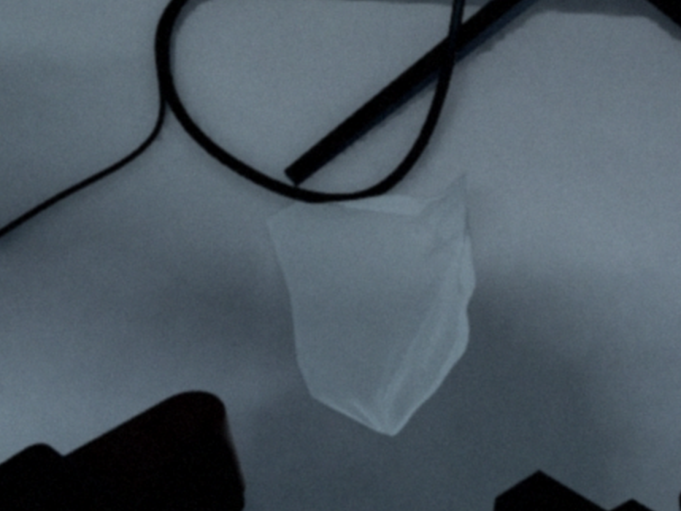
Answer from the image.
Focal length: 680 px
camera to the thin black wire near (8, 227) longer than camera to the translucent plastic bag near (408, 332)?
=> Yes
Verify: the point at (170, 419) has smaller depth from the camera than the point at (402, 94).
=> Yes
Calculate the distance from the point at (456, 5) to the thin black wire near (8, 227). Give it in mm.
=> 213mm
